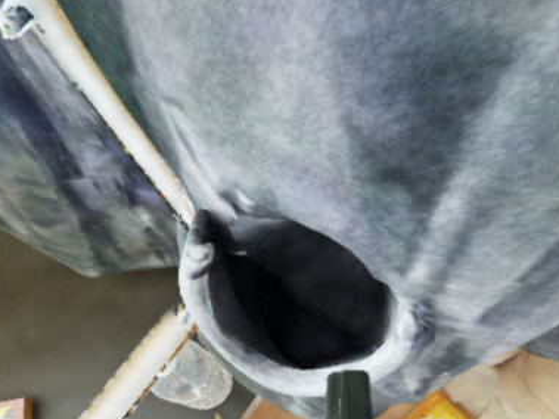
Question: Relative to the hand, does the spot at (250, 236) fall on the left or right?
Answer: left

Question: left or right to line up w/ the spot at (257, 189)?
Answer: left

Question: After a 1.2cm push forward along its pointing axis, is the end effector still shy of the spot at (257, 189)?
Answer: Yes

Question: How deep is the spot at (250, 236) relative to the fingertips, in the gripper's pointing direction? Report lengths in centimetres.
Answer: 10.1

